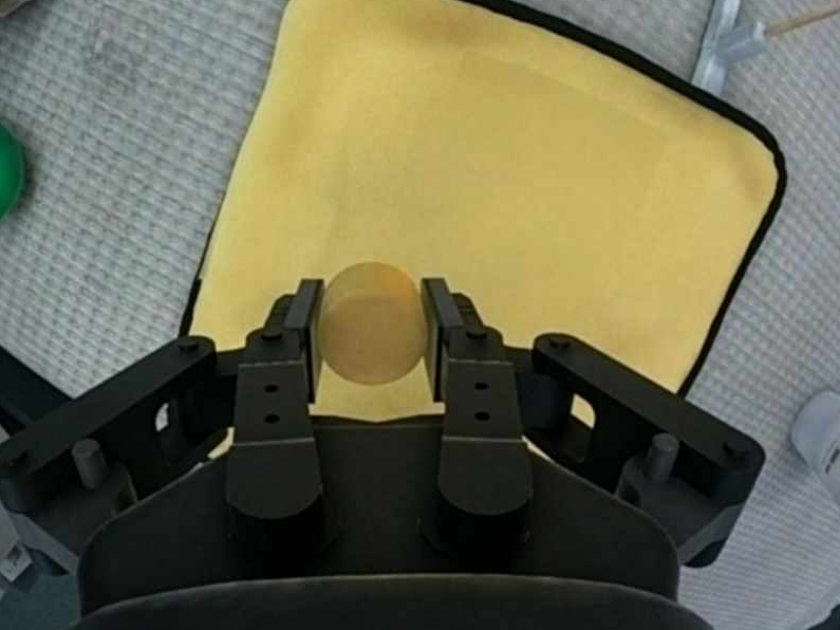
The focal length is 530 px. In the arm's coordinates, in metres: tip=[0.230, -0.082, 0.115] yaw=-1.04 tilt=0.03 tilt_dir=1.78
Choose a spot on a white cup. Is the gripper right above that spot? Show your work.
White cup: pixel (836, 424)
Going straight down, the gripper lands at: (377, 232)
Gap right in the image ≈ 0.317 m
Gap up in the image ≈ -0.125 m
Image right, in the arm's axes = (cos(yaw), sin(yaw)) = (cos(-1.04), sin(-1.04)) = (0.506, -0.862)
Image up, in the arm's axes = (-sin(yaw), cos(yaw)) = (0.862, 0.506)
Move = gap right × image right + gap up × image up = 0.317 × (0.506, -0.862) + (-0.125) × (0.862, 0.506) = (0.053, -0.337) m
New position = tip + move = (0.230, -0.082) + (0.053, -0.337) = (0.283, -0.419) m
Length of the move = √(0.053² + (-0.337)²) = 0.341 m
Lined up (within 0.02 m)? 0.341 ≥ 0.02, so no
